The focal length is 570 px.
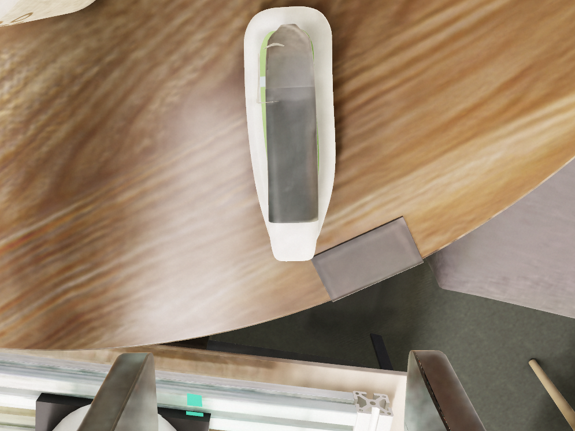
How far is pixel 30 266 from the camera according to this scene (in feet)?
0.952

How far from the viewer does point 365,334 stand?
1.442 metres

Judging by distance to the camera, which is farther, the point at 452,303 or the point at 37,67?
the point at 452,303

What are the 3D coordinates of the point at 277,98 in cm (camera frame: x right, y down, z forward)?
(-0.3, -4.1, 20.1)

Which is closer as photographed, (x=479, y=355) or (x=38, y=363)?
(x=38, y=363)

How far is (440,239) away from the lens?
0.940 ft

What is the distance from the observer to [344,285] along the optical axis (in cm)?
29.2

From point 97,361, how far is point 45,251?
356 millimetres

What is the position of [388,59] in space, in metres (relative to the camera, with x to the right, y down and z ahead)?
(0.046, -0.072, 0.261)

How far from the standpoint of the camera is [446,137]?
0.890 ft

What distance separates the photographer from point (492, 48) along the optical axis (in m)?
0.259

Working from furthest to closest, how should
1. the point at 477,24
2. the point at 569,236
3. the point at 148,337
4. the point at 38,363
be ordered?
the point at 569,236 > the point at 38,363 > the point at 148,337 > the point at 477,24

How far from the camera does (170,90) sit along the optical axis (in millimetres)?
265

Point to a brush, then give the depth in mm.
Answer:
(303, 89), 200 mm

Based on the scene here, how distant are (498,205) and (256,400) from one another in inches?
14.57

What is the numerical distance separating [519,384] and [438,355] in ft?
5.076

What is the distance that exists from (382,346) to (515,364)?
757mm

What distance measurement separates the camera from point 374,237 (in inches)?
11.20
